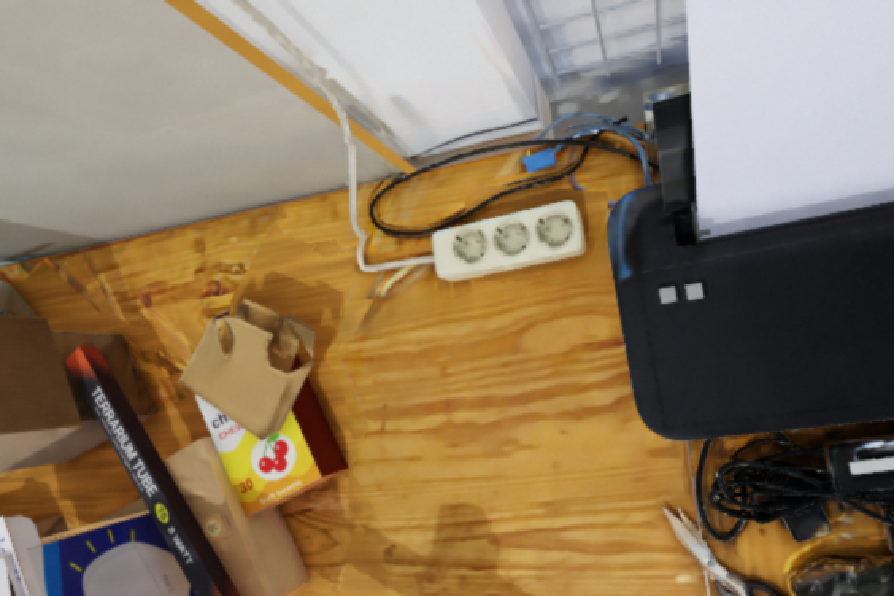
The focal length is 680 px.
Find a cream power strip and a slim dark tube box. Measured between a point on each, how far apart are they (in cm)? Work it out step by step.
Cream power strip: at (504, 243), depth ≈ 72.9 cm
Slim dark tube box: at (164, 496), depth ≈ 75.7 cm
Difference in the image plane ≈ 46.5 cm
Depth difference = 75.7 - 72.9 = 2.8 cm
Straight-line distance = √(difference in the image plane² + depth difference²) = √(46.5² + 2.8²) = 46.6 cm
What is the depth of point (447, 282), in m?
0.773
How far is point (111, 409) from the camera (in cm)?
78.5
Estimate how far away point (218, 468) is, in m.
0.778
